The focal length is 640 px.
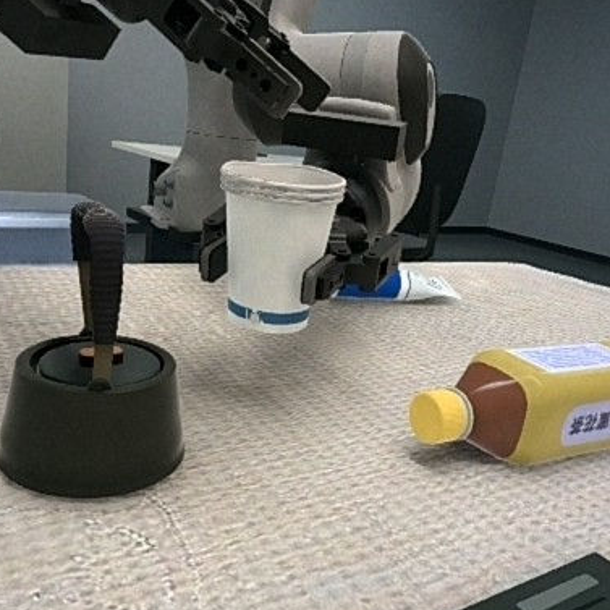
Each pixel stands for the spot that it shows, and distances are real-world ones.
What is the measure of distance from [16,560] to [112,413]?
0.072m

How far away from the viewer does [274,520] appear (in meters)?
0.303

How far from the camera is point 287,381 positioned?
18.61 inches

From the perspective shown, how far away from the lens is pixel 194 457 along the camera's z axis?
34.9 centimetres

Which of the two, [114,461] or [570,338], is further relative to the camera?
[570,338]

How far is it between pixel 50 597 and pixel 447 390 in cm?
23.9

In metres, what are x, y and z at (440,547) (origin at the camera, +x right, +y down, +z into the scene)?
(0.064, 0.114, 0.301)

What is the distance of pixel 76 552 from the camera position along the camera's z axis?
10.28 inches

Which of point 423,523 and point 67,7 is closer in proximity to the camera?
point 423,523

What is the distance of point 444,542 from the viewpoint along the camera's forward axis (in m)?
0.305

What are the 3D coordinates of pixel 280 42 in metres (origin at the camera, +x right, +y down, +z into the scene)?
(-0.016, -0.168, 0.412)

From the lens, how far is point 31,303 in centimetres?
55.9

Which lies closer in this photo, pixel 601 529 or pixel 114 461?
pixel 114 461

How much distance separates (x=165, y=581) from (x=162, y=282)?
1.487ft

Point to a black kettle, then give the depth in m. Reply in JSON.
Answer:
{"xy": [115, 450], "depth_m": 0.296}

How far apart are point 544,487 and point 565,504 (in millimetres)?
16

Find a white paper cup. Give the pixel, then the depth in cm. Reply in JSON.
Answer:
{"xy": [266, 269], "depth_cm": 37.9}

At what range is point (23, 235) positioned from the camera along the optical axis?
81.0cm

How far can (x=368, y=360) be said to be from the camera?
1.762 ft
